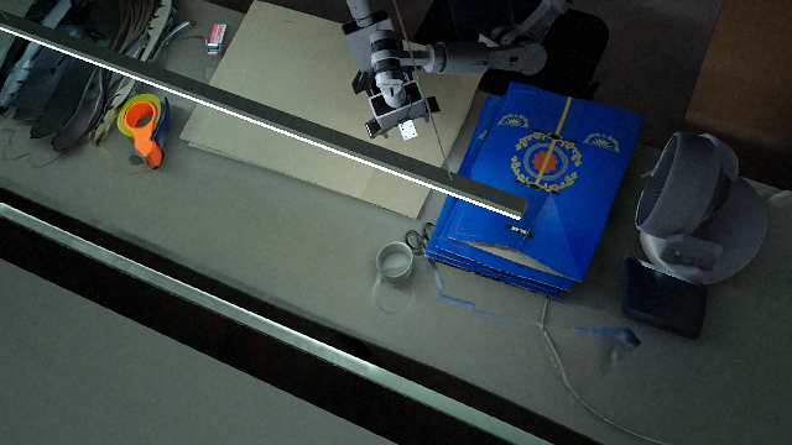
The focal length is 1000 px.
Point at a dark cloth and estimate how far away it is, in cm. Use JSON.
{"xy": [42, 83], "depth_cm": 244.0}
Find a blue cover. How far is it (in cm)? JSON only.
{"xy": [473, 254], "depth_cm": 200.9}
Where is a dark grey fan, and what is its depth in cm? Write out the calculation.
Position in the image: (675, 213)
Opposite edges: (673, 273), (734, 152)
Size in the image = √((734 - 673)² + (273 - 152)²) = 136 px
Real size ≈ 25.5 cm
Distance from the camera = focal length · real size / size in the image = 1000 · 25.5 / 136 = 187.5 cm
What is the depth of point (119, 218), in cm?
227.8
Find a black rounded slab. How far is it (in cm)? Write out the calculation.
Position in the image: (661, 299)
Opposite edges: (622, 285), (705, 313)
Size in the image = √((705 - 622)² + (313 - 285)²) = 88 px
Real size ≈ 16.2 cm
Distance from the camera = focal length · real size / size in the image = 1000 · 16.2 / 88 = 184.1 cm
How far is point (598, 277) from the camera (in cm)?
201.2
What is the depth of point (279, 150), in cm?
225.6
